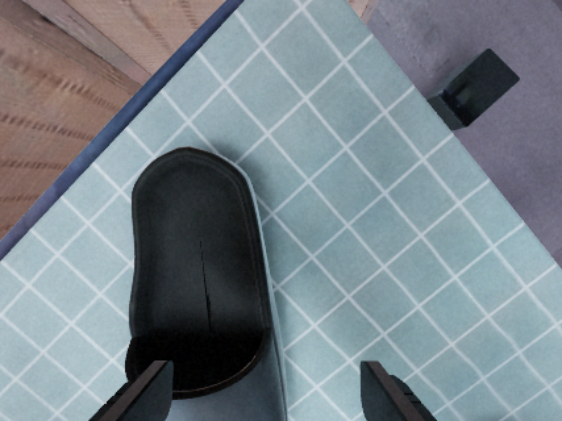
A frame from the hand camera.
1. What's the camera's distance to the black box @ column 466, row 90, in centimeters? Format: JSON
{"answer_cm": 74.8}
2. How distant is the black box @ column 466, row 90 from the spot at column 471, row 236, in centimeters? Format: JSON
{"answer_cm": 83.2}
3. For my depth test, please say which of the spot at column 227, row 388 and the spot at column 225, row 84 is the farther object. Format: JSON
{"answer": "spot at column 225, row 84"}
